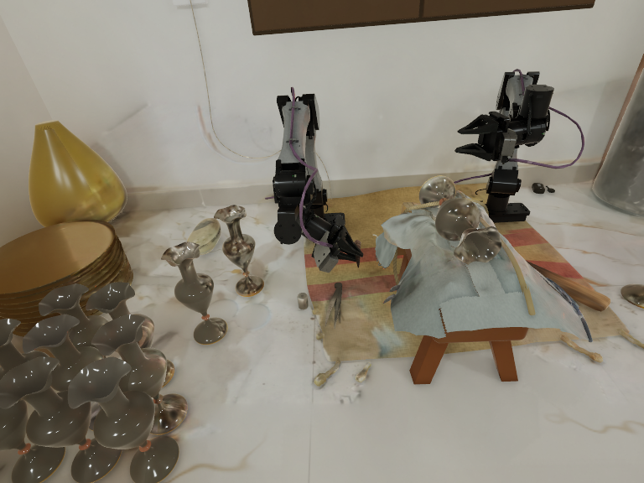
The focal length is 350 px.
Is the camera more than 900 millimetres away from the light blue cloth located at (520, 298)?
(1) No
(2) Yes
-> 1
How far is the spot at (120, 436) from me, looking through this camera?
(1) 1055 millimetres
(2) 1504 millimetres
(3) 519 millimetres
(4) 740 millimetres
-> 3
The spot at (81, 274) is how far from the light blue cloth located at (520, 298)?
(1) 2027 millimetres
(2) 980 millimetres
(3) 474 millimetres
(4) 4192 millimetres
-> 2
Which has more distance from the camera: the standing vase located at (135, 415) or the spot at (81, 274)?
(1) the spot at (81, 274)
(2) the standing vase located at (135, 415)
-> 1
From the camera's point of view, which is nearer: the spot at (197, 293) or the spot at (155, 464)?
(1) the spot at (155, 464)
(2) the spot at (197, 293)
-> 1
